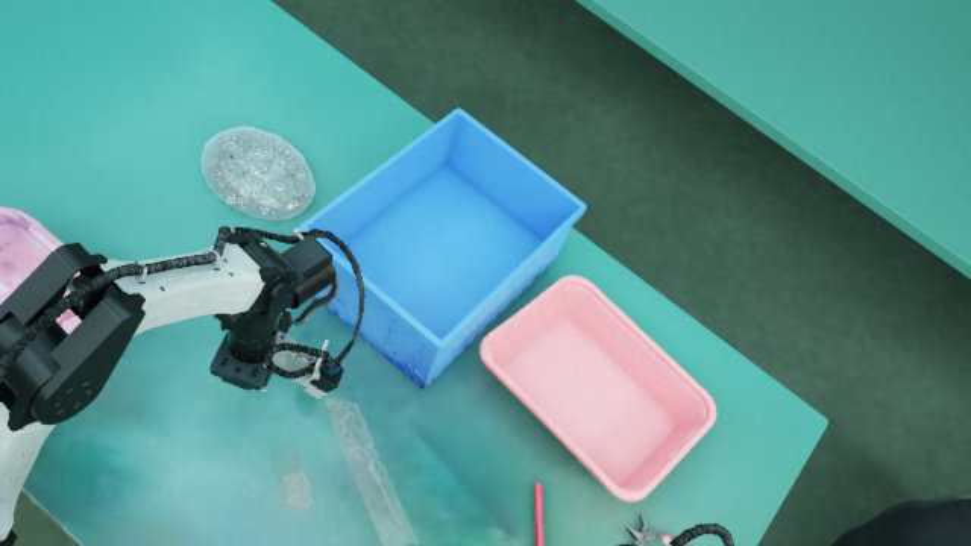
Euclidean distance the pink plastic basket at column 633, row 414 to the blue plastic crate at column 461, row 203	1.4 ft.
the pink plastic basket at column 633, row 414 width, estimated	1.0 ft.
